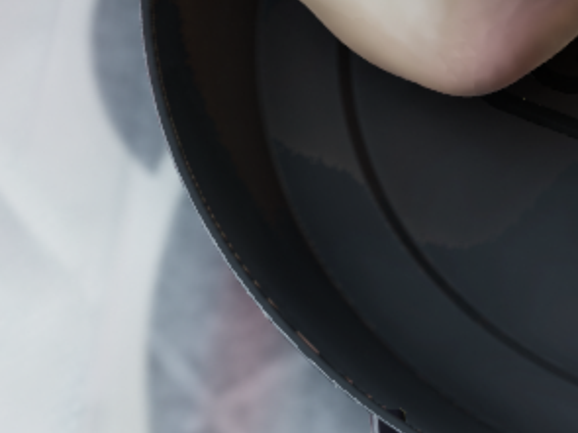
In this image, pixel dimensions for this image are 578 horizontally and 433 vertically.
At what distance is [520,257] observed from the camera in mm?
477

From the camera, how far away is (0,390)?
1.552 feet

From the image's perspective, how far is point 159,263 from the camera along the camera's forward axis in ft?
1.579

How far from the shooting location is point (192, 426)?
470 mm

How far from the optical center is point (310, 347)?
1.479 ft

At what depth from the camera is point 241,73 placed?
487 mm

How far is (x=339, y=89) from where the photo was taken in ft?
1.602

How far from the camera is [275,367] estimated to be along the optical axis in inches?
18.64

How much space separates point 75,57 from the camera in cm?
49.7
